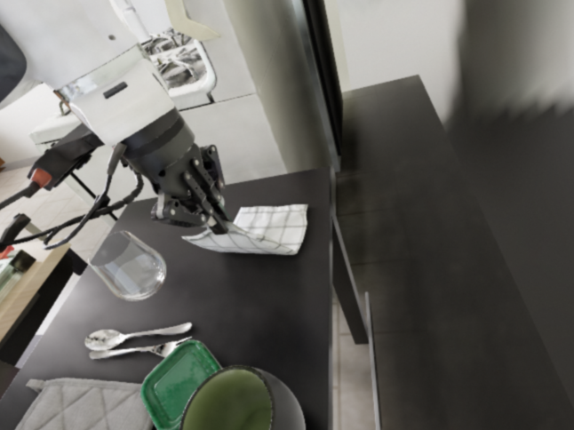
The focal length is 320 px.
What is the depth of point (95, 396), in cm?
42.5
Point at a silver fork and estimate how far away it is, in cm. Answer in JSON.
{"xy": [164, 352], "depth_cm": 45.1}
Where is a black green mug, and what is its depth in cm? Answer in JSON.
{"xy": [235, 408], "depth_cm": 34.8}
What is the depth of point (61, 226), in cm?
37.4
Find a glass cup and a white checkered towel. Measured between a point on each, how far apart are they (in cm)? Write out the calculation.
Glass cup: pixel (131, 280), depth ≈ 48.0 cm
White checkered towel: pixel (254, 238), depth ≈ 42.6 cm
Offset in the image plane ≈ 20.5 cm
Depth offset = 48.0 − 42.6 = 5.4 cm
Total distance = √(offset in the image plane² + depth offset²) = √(20.5² + 5.4²) = 21.2 cm
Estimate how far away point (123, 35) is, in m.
0.268
